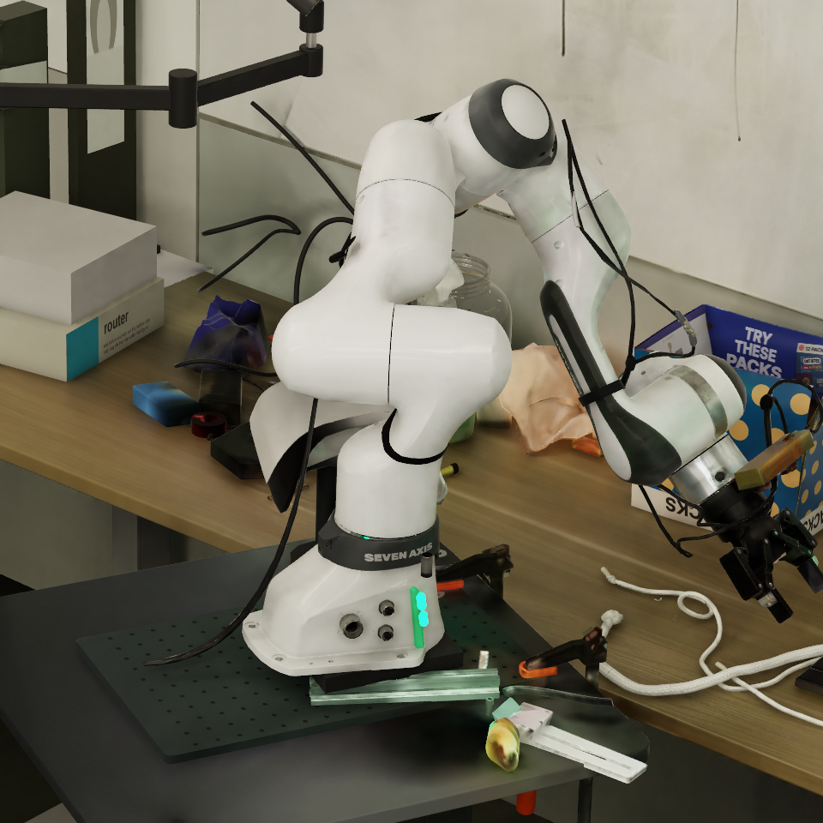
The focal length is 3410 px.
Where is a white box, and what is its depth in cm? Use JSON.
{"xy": [43, 240], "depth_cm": 478.6}
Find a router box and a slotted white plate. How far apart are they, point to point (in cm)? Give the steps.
Router box: at (64, 352), depth ≈ 469.8 cm
Slotted white plate: at (529, 715), depth ≈ 371.2 cm
Difference in the image plane ≈ 76.6 cm
Depth difference = 469.8 − 371.2 = 98.6 cm
Total distance = √(difference in the image plane² + depth difference²) = √(76.6² + 98.6²) = 124.9 cm
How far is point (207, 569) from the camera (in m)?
4.02
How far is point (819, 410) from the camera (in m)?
4.10
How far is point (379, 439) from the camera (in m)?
3.68
